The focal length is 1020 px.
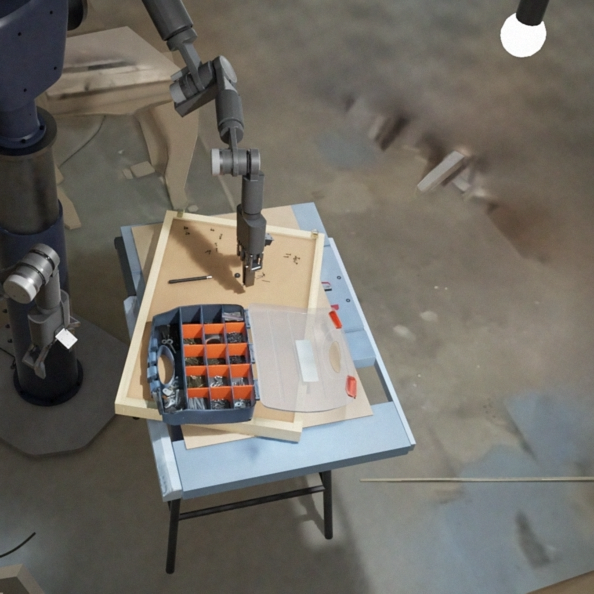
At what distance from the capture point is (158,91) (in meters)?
3.370

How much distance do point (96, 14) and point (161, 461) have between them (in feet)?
6.642

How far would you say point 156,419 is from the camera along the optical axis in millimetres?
2236

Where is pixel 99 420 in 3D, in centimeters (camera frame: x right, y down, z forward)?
(-60.2, 37.5, 311.6)

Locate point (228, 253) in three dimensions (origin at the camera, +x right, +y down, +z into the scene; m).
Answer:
(-0.168, -0.106, 2.520)

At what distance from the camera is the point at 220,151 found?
2.143 m

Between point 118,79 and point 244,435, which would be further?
point 118,79

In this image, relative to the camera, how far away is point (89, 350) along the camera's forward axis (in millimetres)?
3276

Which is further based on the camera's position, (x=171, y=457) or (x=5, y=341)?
(x=5, y=341)

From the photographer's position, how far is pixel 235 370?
7.393 feet

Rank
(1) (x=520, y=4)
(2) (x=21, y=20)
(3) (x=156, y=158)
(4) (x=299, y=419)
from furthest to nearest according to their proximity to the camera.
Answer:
(3) (x=156, y=158)
(4) (x=299, y=419)
(2) (x=21, y=20)
(1) (x=520, y=4)

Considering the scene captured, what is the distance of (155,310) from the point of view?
2385 millimetres

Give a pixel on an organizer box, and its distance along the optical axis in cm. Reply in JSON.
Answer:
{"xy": [289, 381], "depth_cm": 226.1}

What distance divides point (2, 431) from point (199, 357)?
104.6 centimetres

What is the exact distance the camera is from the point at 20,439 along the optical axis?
304.4 centimetres

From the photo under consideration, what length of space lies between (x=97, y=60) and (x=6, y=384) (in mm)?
1086

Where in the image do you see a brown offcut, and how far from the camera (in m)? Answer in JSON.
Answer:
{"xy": [130, 108], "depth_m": 3.315}

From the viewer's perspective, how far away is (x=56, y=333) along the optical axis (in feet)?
6.564

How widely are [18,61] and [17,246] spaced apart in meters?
0.599
